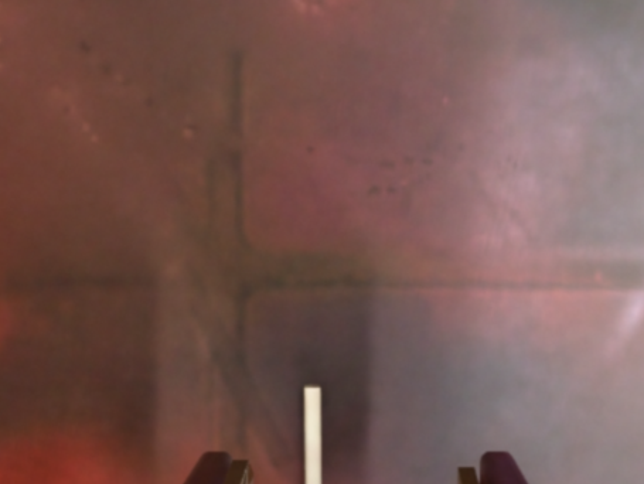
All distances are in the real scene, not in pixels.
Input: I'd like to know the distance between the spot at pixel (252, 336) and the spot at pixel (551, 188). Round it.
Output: Around 0.05 m.
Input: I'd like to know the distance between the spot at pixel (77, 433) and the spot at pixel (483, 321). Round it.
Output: Around 0.06 m.
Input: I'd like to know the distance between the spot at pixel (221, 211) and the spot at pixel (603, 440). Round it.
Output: Around 0.07 m.
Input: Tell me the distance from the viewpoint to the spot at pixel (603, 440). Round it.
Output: It's about 0.20 m away.
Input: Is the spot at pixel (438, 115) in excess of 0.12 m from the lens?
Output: Yep
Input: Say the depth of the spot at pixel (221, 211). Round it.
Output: That's 0.20 m.
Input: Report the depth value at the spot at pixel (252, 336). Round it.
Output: Around 0.20 m.
